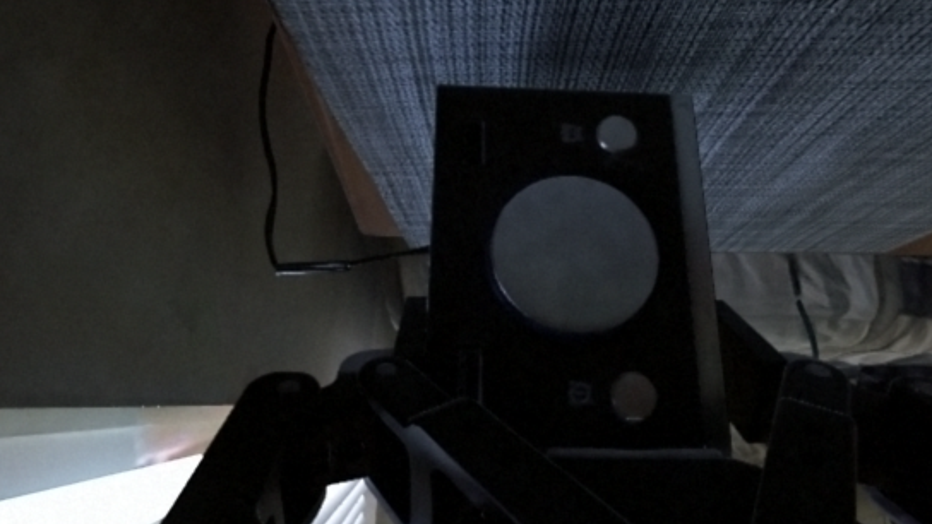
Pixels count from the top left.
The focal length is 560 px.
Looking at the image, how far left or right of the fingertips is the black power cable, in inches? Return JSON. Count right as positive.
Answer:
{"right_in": -3.3}
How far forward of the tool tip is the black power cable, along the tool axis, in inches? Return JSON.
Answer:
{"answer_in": 1.2}
